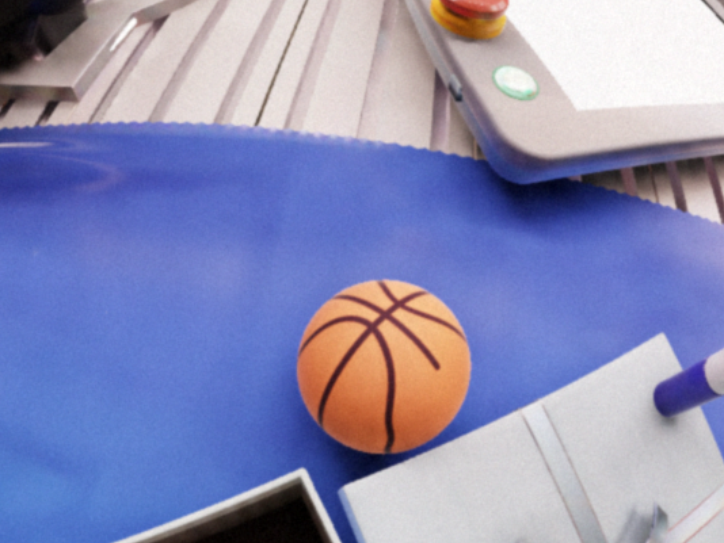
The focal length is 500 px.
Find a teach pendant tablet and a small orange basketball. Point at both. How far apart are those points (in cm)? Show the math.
Teach pendant tablet: at (538, 11), depth ≈ 25.0 cm
Small orange basketball: at (408, 389), depth ≈ 14.4 cm
Difference across the image ≈ 23.5 cm
Depth difference = 25.0 - 14.4 = 10.6 cm
Distance = √(difference across the image² + depth difference²) = √(23.5² + 10.6²) = 25.8 cm
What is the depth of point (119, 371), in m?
0.20
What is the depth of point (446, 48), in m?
0.23
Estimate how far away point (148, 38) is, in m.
0.32
